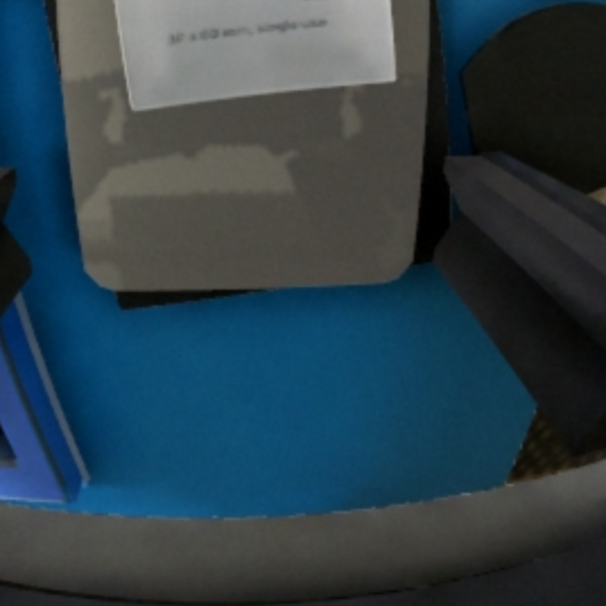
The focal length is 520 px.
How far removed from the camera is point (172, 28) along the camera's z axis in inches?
3.27

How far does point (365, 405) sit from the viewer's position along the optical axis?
145mm

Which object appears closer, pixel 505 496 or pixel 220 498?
pixel 505 496

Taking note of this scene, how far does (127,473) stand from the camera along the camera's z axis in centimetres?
15.0

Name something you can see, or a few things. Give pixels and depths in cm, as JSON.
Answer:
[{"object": "glossy grey rectangular sheet", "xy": [206, 206], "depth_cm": 10.4}]

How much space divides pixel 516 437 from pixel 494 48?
12.2cm

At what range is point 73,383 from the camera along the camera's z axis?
0.131 metres

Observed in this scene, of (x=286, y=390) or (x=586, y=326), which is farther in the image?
(x=286, y=390)

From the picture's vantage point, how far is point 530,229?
6.5cm

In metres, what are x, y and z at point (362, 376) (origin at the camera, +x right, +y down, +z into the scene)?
(0.016, 0.020, 0.139)

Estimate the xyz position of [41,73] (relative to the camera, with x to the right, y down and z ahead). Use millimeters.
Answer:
(-54, -46, 91)

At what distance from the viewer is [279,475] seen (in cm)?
15.6

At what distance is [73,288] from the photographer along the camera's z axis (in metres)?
0.117

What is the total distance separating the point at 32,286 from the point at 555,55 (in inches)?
5.27

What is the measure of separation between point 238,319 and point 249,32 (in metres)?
0.067

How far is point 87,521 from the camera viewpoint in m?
0.024

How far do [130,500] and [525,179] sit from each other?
146mm
